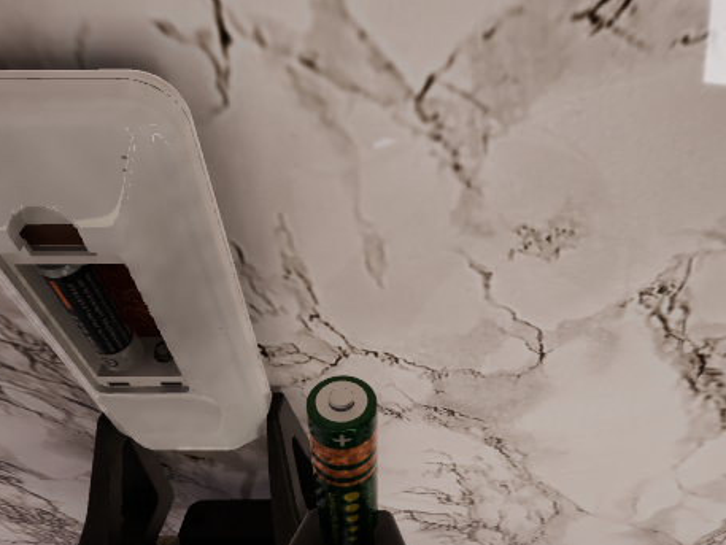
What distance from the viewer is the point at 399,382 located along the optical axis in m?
0.203

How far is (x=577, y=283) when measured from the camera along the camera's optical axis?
0.538 feet

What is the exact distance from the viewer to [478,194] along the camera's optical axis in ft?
0.461

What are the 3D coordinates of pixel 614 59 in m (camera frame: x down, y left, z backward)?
(-0.040, -0.047, -0.115)

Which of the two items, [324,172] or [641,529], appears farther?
[641,529]

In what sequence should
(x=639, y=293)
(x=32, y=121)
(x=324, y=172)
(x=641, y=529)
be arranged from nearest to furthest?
1. (x=32, y=121)
2. (x=324, y=172)
3. (x=639, y=293)
4. (x=641, y=529)

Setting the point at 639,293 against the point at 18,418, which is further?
the point at 18,418

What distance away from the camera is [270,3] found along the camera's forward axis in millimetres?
108

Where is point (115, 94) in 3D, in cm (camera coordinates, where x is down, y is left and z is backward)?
(-2.9, 4.0, -10.1)

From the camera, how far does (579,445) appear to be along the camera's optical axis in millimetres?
237

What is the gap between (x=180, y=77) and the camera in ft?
0.389

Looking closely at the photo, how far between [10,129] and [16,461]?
0.657 feet

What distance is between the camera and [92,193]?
105 millimetres

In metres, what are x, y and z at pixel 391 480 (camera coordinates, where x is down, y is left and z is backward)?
(0.090, -0.012, -0.264)

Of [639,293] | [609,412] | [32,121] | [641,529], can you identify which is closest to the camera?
[32,121]

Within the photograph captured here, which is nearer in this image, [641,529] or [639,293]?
[639,293]

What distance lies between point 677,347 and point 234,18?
0.157 m

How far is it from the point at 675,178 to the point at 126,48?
0.118 meters

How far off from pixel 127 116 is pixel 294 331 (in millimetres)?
94

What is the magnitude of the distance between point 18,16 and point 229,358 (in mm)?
88

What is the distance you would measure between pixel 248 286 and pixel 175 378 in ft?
0.099

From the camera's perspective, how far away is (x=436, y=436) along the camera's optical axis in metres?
0.232

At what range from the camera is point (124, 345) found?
5.83 inches
